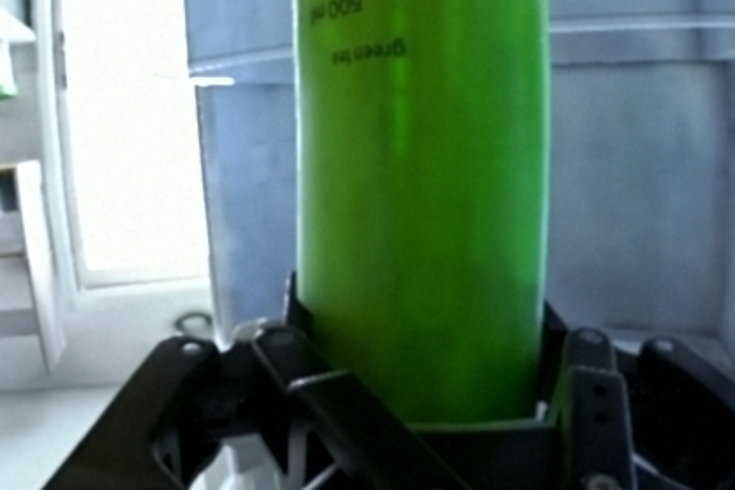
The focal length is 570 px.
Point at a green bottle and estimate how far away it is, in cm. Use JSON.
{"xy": [453, 279], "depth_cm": 11.3}
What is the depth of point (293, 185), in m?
0.468
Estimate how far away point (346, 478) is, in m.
0.081
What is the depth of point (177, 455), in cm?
9.8
